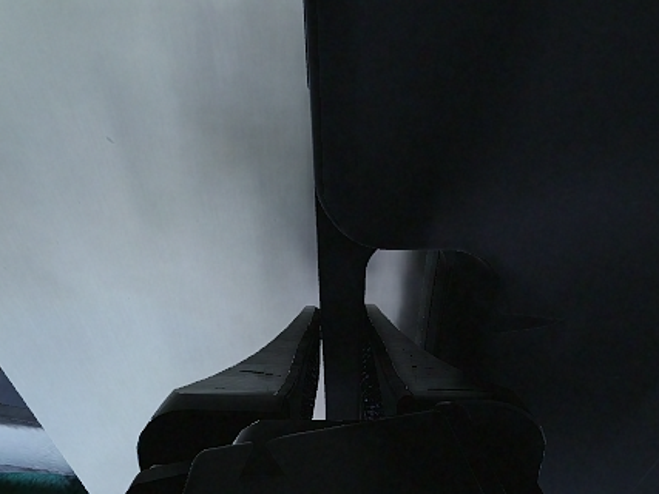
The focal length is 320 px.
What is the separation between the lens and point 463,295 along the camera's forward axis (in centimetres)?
8.3

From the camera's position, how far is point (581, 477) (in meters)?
0.10

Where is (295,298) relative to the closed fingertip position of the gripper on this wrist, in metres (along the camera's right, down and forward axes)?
(-0.022, -0.005, 0.041)

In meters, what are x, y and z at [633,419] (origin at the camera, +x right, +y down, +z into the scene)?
(0.086, 0.049, 0.087)

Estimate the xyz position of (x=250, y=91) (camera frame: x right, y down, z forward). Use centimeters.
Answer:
(-2.9, -5.7, 11.9)

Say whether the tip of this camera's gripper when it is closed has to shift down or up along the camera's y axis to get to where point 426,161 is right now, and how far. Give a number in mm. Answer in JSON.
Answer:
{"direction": "up", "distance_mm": 46}

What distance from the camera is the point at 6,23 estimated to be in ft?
0.38

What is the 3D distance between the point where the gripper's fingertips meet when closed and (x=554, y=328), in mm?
72

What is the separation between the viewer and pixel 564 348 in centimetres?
7.4

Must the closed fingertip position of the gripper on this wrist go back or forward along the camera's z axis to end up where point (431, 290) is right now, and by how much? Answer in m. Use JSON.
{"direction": "back", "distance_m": 0.018}

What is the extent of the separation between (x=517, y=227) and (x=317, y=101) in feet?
0.15

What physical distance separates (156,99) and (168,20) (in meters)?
0.03

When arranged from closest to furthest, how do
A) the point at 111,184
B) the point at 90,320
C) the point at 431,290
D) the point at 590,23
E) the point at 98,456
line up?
the point at 590,23
the point at 431,290
the point at 111,184
the point at 90,320
the point at 98,456

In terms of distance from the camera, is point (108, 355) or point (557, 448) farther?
point (108, 355)

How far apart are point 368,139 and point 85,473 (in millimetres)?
366

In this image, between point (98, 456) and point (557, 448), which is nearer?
point (557, 448)

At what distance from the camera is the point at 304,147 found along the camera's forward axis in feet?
0.42

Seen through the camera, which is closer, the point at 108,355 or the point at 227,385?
the point at 227,385

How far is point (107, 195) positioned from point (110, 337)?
0.302 ft

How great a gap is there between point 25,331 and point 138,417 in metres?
0.09

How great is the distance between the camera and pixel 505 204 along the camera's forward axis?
0.192 ft

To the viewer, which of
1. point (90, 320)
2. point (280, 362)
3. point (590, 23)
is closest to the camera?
point (590, 23)

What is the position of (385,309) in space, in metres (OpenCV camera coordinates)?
(0.029, 0.032, 0.162)

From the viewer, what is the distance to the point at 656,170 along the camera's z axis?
0.06 m

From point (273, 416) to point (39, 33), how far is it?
0.15 meters

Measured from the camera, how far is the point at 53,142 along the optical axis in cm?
13.6

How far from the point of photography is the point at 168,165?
136 mm
